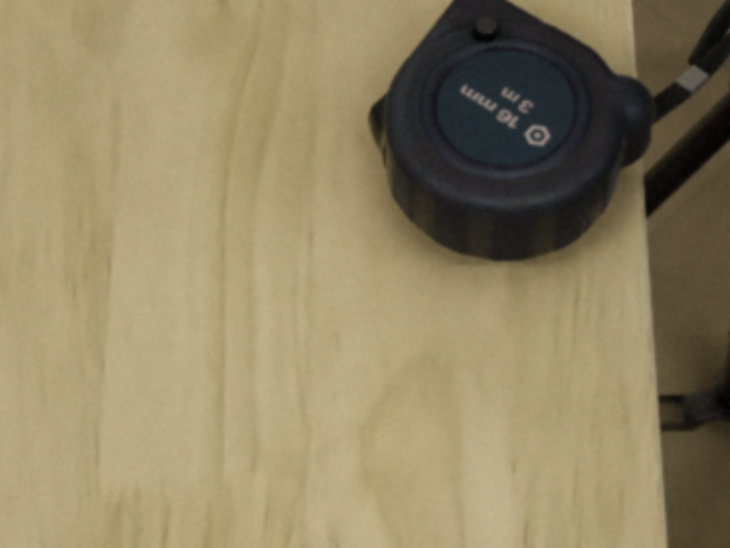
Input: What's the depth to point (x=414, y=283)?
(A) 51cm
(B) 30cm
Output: A
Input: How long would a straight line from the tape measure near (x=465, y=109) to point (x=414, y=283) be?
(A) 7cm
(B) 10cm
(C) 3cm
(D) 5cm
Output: D
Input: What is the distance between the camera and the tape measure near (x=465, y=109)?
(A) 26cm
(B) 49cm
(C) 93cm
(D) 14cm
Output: B
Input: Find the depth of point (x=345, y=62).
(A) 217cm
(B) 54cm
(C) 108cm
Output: B
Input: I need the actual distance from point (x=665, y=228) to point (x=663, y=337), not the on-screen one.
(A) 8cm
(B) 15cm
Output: A
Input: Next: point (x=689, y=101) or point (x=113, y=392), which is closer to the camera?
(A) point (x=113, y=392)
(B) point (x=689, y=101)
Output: A
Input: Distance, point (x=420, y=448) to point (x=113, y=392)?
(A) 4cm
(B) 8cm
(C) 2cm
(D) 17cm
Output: B
